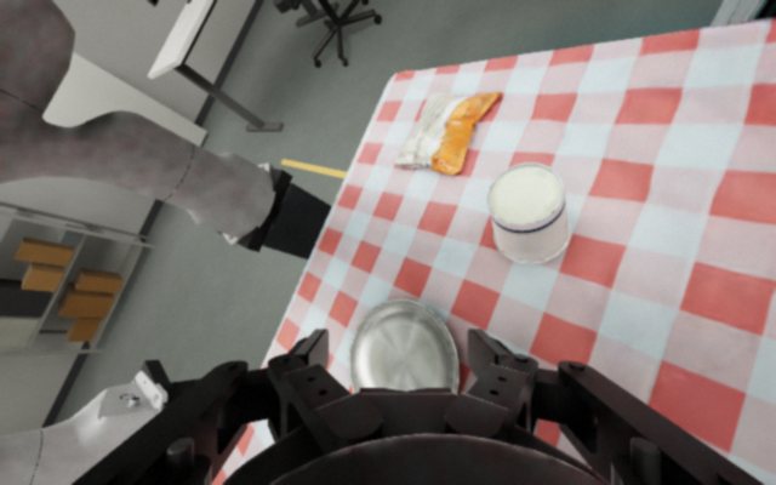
Relative to the end effector, the white paper cup near x=525, y=214 falls on the right.
Relative to the end effector, point x=690, y=429 falls on the right.
Relative to the end effector, point x=702, y=47 falls on the right.
Relative to the end effector, point x=617, y=312 falls on the right.
From where the picture was taken, the white paper cup near x=525, y=214 is about 19.5 cm away.
The up/down offset of the white paper cup near x=525, y=214 from the tool axis, in the tool frame, is 8.2 cm up.
The camera sees point x=617, y=312 at a depth of 21.4 cm.
Ignoring sideways offset, point x=690, y=429 is ahead of the fingertips along the gripper's pointing direction by 2.5 cm.
